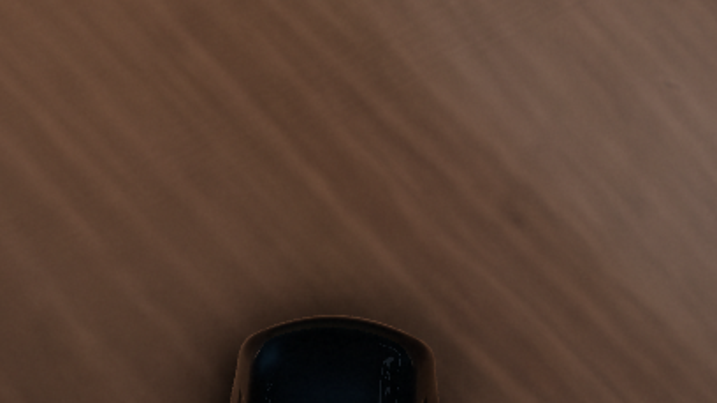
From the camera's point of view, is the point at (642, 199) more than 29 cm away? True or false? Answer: false
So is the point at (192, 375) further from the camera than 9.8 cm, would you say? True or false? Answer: true
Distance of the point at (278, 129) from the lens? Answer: 14 cm
